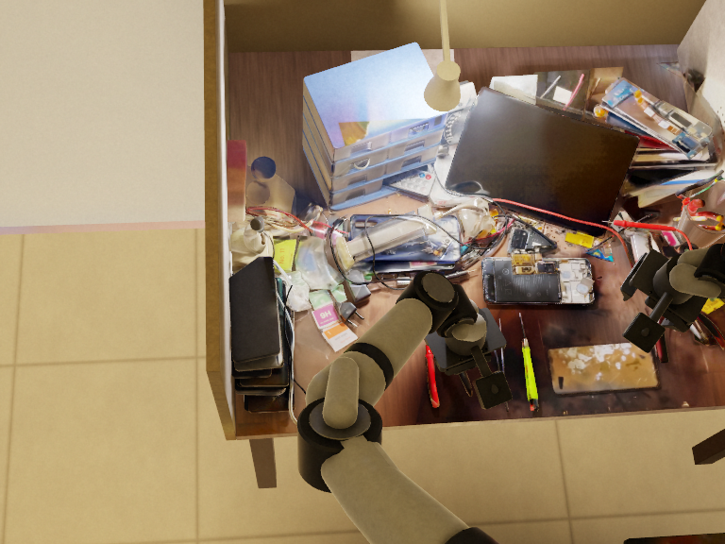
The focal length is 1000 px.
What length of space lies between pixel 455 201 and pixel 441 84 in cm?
31.4

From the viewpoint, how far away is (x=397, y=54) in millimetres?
1491

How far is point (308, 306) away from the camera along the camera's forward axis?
1.542 meters

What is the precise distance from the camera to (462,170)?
5.257 ft

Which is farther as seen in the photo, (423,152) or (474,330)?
(423,152)

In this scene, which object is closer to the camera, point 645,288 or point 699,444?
point 645,288

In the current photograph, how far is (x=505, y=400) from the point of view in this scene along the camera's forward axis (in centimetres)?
135.4

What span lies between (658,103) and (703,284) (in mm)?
423

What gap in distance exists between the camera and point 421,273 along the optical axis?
1.256 m

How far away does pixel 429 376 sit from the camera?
4.963 ft

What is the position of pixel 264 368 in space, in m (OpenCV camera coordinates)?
(-0.137, 0.135, 1.403)

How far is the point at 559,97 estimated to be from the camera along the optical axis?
1.636 m

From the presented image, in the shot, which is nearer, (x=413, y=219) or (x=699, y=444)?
(x=413, y=219)

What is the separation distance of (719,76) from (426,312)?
2.358ft

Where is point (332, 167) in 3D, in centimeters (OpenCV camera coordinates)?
(-4.4, -15.6, 149.9)

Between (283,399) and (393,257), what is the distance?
28.6 cm

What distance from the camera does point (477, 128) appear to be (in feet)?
5.188
